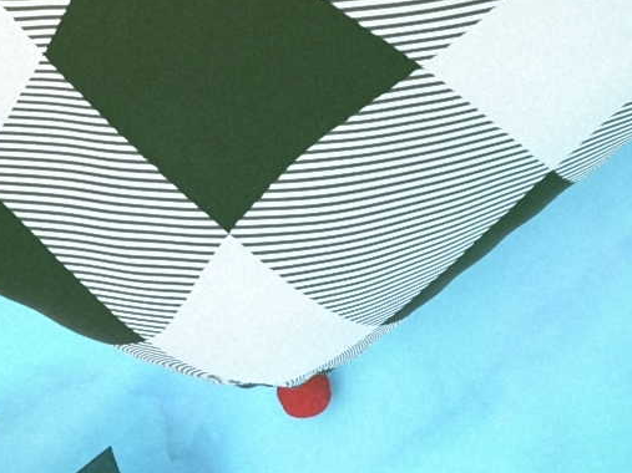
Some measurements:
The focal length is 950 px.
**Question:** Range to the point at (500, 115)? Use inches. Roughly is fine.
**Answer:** about 12 in

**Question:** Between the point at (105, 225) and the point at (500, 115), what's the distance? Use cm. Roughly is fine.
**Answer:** about 14 cm

